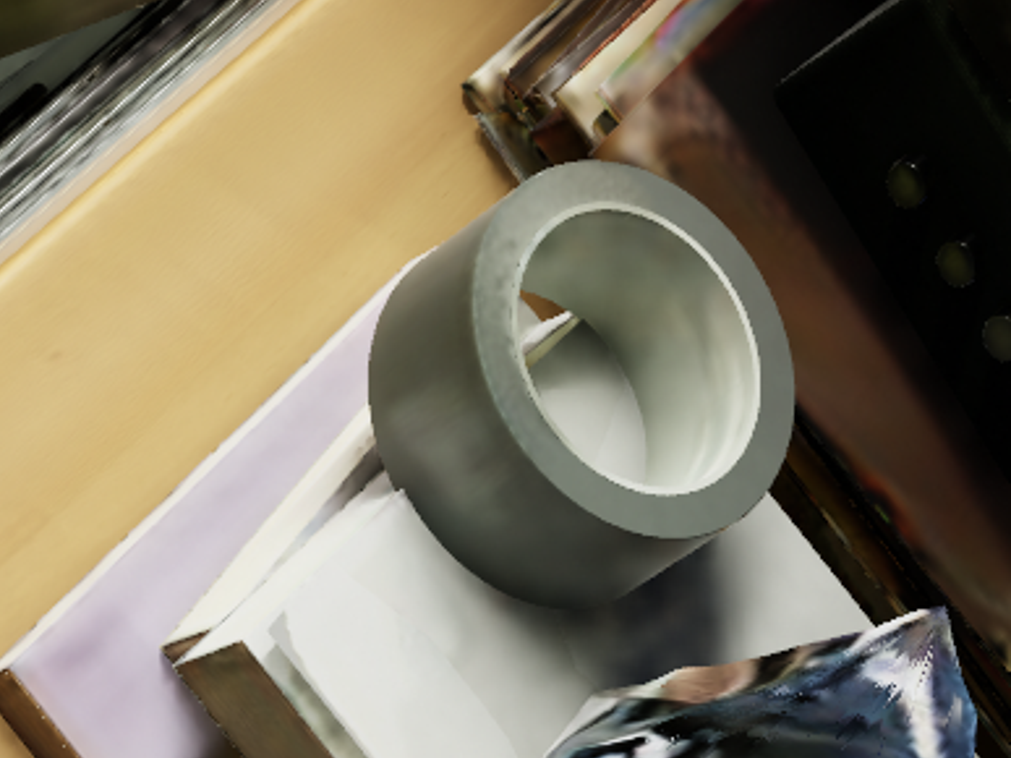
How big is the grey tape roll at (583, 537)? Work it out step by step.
Actual span ≈ 10.3 cm
Edge pixels: (463, 227), (702, 545)
Apparent span = sqrt((702 - 463)^2 + (545 - 227)^2) = 398 px
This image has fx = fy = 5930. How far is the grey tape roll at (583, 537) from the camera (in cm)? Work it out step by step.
Distance = focal length * actual span / apparent span = 5930 * 10.3 / 398 = 153.5 cm
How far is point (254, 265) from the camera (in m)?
1.65
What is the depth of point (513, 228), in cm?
153.4
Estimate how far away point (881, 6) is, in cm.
169.2
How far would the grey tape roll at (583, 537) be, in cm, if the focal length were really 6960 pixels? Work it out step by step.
Distance = focal length * actual span / apparent span = 6960 * 10.3 / 398 = 180.1 cm
